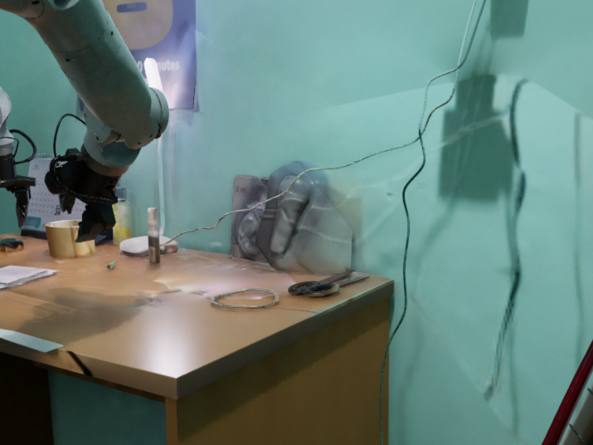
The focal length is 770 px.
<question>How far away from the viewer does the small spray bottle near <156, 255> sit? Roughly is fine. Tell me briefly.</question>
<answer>Depth: 1.5 m.</answer>
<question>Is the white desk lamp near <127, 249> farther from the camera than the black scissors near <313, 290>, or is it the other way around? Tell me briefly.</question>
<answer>I'd go with the white desk lamp.</answer>
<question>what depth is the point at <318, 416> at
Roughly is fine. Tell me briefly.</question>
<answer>I'd say 1.2 m.</answer>
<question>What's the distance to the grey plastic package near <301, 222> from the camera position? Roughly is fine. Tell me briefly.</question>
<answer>About 1.4 m from the camera.</answer>
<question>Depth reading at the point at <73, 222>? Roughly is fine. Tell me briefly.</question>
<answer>Roughly 1.6 m from the viewpoint.</answer>
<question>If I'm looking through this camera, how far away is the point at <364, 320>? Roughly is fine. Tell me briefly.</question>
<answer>Looks like 1.3 m.</answer>
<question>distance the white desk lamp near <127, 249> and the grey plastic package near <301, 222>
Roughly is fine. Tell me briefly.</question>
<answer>Approximately 0.4 m.</answer>
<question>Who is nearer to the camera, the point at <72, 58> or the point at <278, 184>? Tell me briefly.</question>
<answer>The closer one is the point at <72, 58>.</answer>
